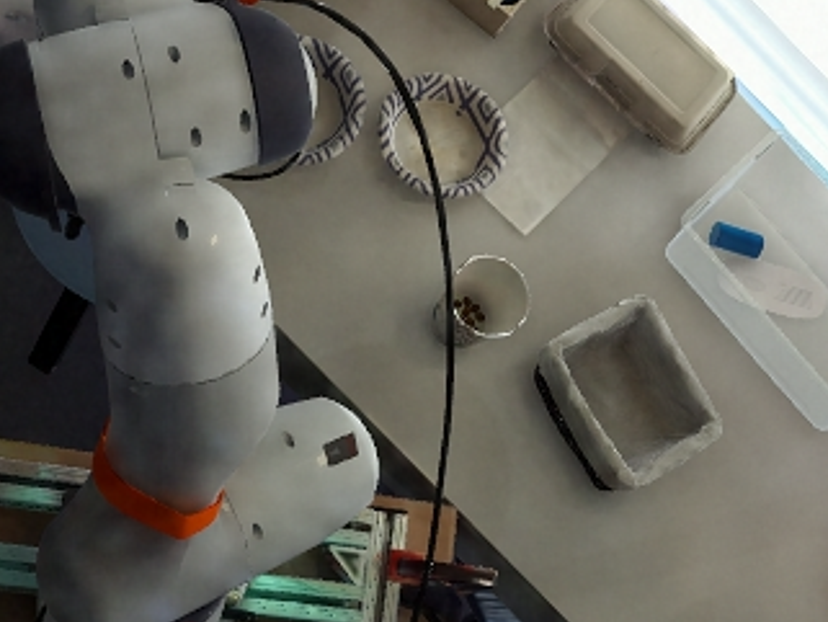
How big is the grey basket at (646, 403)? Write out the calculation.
Physical size ≈ 18.4 cm
Opposite edges: (581, 322), (666, 472)
Size in pixels = √((666 − 581)² + (472 − 322)²) = 172 px
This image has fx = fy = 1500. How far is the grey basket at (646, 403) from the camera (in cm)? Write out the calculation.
Distance = focal length × physical size ÷ size in pixels = 1500 × 18.4 ÷ 172 = 160.5 cm
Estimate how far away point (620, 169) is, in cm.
182.0
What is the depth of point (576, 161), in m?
1.79
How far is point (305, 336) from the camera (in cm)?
159.0
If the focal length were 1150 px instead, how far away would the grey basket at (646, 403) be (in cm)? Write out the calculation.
Distance = focal length × physical size ÷ size in pixels = 1150 × 18.4 ÷ 172 = 123.0 cm
